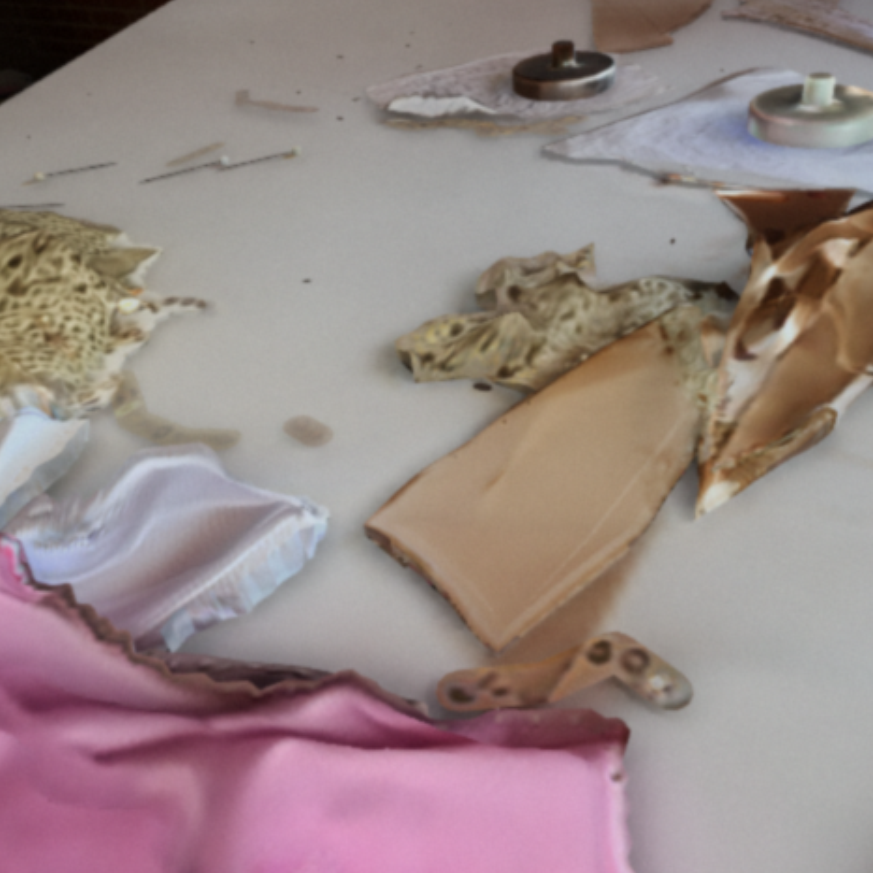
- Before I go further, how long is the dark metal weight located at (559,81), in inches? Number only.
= 2.6
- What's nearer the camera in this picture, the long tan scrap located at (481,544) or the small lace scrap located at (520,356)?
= long tan scrap
